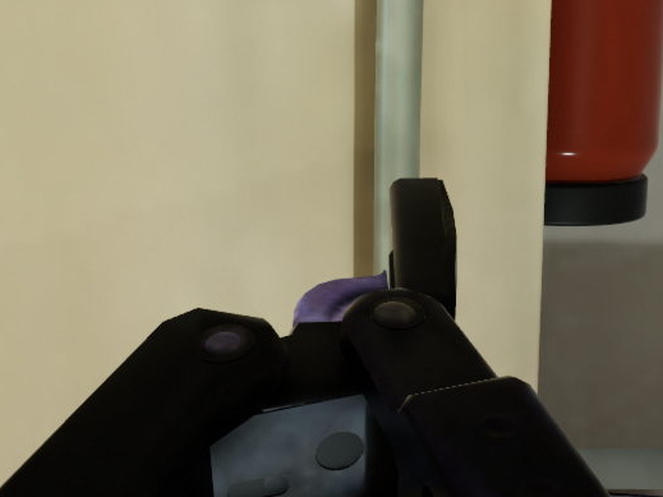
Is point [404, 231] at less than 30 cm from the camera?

Yes

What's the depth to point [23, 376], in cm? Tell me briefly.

The range from the camera to point [23, 376] is 34.2 cm.

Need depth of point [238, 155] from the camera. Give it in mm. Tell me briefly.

Measured from the camera, point [238, 155] is 330 mm away.

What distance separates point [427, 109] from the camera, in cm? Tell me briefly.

Point [427, 109] has a depth from the camera of 32.8 cm.

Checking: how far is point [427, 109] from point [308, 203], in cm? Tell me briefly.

The straight-line distance between point [427, 109] and point [308, 203] is 4.4 cm.

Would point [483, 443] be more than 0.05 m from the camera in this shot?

Yes

